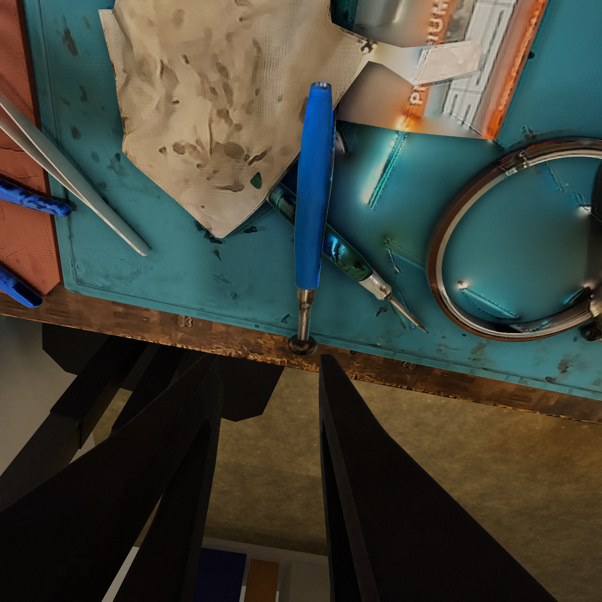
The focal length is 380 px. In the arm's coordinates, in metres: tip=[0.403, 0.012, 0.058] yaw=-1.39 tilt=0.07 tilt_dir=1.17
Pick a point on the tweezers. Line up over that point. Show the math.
Tweezers: at (30, 140)
Spot straight below the gripper: (295, 239)
Error right in the picture ≈ -0.096 m
Error up in the picture ≈ 0.041 m
Picture right, in the arm's axes = (cos(yaw), sin(yaw)) = (cos(-1.39), sin(-1.39)) = (0.180, -0.984)
Picture up, in the arm's axes = (-sin(yaw), cos(yaw)) = (0.984, 0.180)
Move = error right × picture right + error up × picture up = -0.096 × (0.180, -0.984) + 0.041 × (0.984, 0.180) = (0.023, 0.102) m
New position = tip + move = (0.403, 0.012) + (0.023, 0.102) = (0.426, 0.114) m
Length of the move = √(0.023² + 0.102²) = 0.105 m
Lined up before moving (within 0.02 m)? 0.105 ≥ 0.02, so no
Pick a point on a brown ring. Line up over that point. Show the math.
Brown ring: at (444, 222)
Spot straight below the gripper: (295, 239)
Error right in the picture ≈ 0.060 m
Error up in the picture ≈ 0.012 m
Picture right, in the arm's axes = (cos(yaw), sin(yaw)) = (cos(-1.39), sin(-1.39)) = (0.180, -0.984)
Picture up, in the arm's axes = (-sin(yaw), cos(yaw)) = (0.984, 0.180)
Move = error right × picture right + error up × picture up = 0.060 × (0.180, -0.984) + 0.012 × (0.984, 0.180) = (0.023, -0.057) m
New position = tip + move = (0.403, 0.012) + (0.023, -0.057) = (0.426, -0.045) m
Length of the move = √(0.023² + (-0.057)²) = 0.061 m
Lined up before moving (within 0.02 m)? 0.061 ≥ 0.02, so no
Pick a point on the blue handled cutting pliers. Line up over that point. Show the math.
Blue handled cutting pliers: at (15, 198)
Spot straight below the gripper: (295, 239)
Error right in the picture ≈ -0.113 m
Error up in the picture ≈ 0.019 m
Picture right, in the arm's axes = (cos(yaw), sin(yaw)) = (cos(-1.39), sin(-1.39)) = (0.180, -0.984)
Picture up, in the arm's axes = (-sin(yaw), cos(yaw)) = (0.984, 0.180)
Move = error right × picture right + error up × picture up = -0.113 × (0.180, -0.984) + 0.019 × (0.984, 0.180) = (-0.002, 0.115) m
New position = tip + move = (0.403, 0.012) + (-0.002, 0.115) = (0.401, 0.127) m
Length of the move = √((-0.002)² + 0.115²) = 0.115 m
Lined up before moving (within 0.02 m)? 0.115 ≥ 0.02, so no
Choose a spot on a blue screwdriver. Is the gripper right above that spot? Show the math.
Blue screwdriver: at (318, 162)
Spot straight below the gripper: (295, 239)
Error right in the picture ≈ 0.010 m
Error up in the picture ≈ 0.037 m
Picture right, in the arm's axes = (cos(yaw), sin(yaw)) = (cos(-1.39), sin(-1.39)) = (0.180, -0.984)
Picture up, in the arm's axes = (-sin(yaw), cos(yaw)) = (0.984, 0.180)
Move = error right × picture right + error up × picture up = 0.010 × (0.180, -0.984) + 0.037 × (0.984, 0.180) = (0.038, -0.003) m
New position = tip + move = (0.403, 0.012) + (0.038, -0.003) = (0.441, 0.009) m
Length of the move = √(0.038² + (-0.003)²) = 0.038 m
Lined up (within 0.02 m)? 0.038 ≥ 0.02, so no
